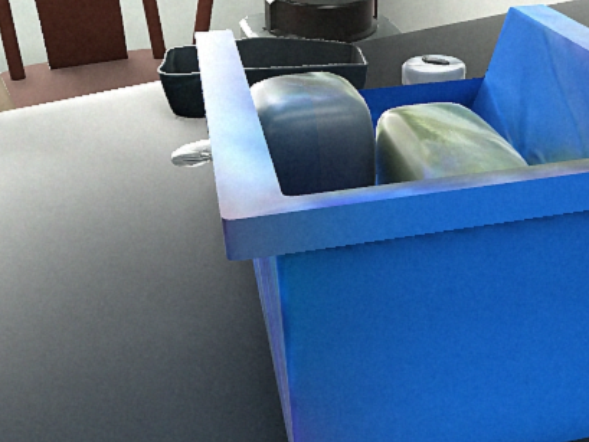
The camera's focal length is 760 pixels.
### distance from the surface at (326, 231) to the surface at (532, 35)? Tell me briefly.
My estimate is 15.0 centimeters.

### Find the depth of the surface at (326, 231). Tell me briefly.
Somewhere near 14.6 centimeters.

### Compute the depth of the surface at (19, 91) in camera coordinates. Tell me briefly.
144.2 centimeters from the camera.

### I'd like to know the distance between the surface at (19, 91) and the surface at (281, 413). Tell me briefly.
Around 135.6 centimeters, point to point.

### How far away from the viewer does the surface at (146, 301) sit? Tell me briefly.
Approximately 26.7 centimeters.

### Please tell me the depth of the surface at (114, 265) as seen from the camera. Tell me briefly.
Approximately 28.9 centimeters.

